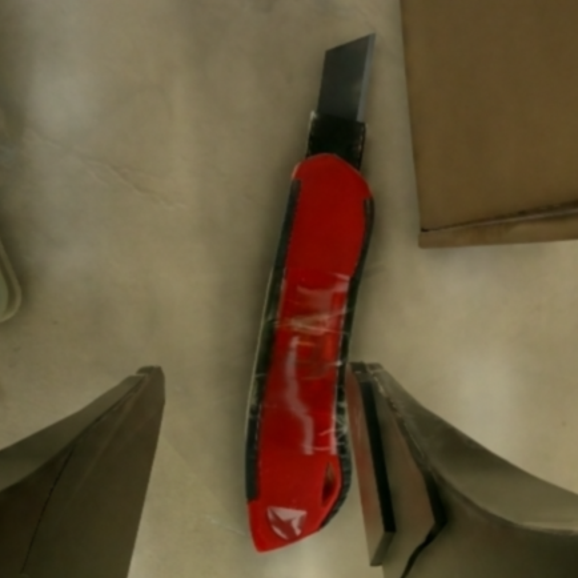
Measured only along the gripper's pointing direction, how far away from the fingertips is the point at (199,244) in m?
0.059 m
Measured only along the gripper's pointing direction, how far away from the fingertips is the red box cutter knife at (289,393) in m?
0.009 m
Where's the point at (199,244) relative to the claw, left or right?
left
